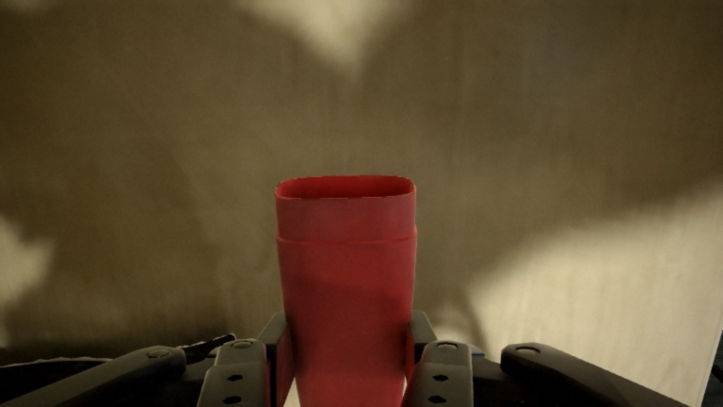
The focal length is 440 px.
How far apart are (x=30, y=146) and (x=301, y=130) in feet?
0.432

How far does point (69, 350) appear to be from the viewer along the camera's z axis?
24.4 centimetres

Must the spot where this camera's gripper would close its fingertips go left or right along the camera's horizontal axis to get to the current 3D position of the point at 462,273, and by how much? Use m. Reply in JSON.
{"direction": "right", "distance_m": 0.057}

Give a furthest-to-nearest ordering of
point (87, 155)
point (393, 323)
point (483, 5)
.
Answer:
point (87, 155) → point (483, 5) → point (393, 323)

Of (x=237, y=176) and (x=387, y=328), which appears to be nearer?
(x=387, y=328)

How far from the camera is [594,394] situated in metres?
0.083

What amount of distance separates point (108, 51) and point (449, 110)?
157mm

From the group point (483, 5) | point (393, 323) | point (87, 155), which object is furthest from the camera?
point (87, 155)

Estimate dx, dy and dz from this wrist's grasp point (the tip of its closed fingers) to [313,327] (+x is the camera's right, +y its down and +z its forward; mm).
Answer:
(-11, -10, -20)

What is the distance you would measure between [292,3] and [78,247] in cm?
16.4

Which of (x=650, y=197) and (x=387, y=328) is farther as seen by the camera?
(x=650, y=197)

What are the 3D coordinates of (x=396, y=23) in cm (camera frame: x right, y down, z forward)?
(1.5, -7.9, 19.1)

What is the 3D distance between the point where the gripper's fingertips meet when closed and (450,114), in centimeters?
11.1

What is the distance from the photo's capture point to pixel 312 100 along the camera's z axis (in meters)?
0.201

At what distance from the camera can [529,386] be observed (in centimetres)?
9.9

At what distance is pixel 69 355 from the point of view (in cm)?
24.5

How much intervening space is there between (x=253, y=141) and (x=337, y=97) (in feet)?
0.148

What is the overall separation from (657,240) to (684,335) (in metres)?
0.060

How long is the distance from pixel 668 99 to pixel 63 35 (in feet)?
0.902

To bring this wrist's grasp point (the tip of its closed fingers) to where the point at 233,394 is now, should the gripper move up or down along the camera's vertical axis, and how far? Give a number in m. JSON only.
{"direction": "up", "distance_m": 0.017}

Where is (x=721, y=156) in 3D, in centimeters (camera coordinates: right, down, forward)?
(17.0, -2.2, 20.6)

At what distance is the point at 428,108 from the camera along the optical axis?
20.1 centimetres

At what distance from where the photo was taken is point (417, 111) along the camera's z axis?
202 millimetres

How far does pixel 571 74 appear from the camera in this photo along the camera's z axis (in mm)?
196

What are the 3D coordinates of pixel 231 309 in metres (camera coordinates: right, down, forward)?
(-0.070, 0.057, 0.234)

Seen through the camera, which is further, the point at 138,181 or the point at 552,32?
the point at 138,181

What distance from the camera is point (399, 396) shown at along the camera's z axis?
15.2 cm
